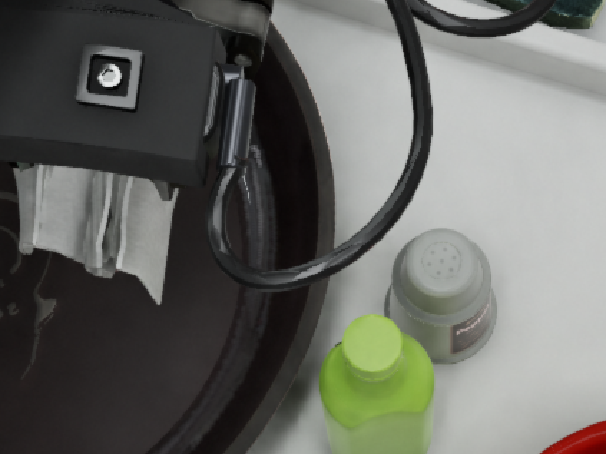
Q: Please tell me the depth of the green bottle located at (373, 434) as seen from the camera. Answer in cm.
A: 61.2 cm
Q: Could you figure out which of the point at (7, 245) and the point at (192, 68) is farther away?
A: The point at (7, 245)
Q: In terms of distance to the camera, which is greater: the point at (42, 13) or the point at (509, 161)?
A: The point at (509, 161)
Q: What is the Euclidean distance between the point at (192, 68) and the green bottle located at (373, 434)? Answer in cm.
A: 25.9 cm
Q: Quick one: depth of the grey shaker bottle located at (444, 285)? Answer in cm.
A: 62.0 cm
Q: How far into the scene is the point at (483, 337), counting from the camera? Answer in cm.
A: 67.9 cm
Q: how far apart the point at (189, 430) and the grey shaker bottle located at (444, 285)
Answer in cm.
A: 13.1 cm
